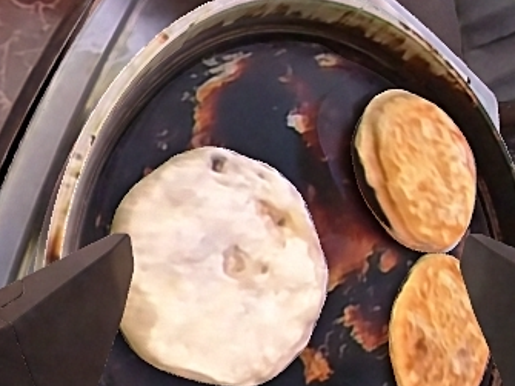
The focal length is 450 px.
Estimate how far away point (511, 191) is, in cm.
49.7
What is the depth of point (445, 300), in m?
0.426
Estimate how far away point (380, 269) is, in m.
0.405
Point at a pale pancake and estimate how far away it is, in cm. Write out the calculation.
Pixel: (234, 232)
Endpoints: (208, 147), (231, 385)
Size in the image = √((231 - 208)² + (385 - 147)²) = 239 px
True size ≈ 16.9 cm
Distance from the camera = focal length × true size / size in the image = 450 × 16.9 / 239 = 31.8 cm
